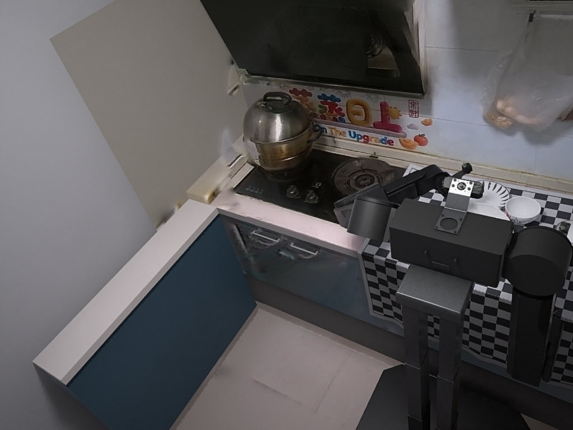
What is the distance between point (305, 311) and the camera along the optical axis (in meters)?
2.428

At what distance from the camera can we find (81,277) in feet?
6.068

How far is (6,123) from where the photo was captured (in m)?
1.481

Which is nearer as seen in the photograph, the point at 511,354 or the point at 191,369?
the point at 511,354

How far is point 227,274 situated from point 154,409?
2.286ft

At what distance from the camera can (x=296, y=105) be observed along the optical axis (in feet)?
6.760

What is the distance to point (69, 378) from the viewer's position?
66.55 inches

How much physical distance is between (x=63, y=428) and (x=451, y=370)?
1579mm

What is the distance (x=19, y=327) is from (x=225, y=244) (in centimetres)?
94.4

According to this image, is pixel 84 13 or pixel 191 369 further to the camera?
pixel 191 369

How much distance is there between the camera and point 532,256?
99.9 centimetres

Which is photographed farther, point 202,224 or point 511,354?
point 202,224

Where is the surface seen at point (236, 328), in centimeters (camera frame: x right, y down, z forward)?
(-27.2, 61.5, 257.4)

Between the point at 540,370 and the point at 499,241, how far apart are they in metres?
0.405

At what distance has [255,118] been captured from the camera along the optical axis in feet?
6.679

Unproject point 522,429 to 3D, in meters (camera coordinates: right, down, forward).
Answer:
(0.906, 0.822, 1.823)

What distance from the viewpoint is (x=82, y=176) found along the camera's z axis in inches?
68.89
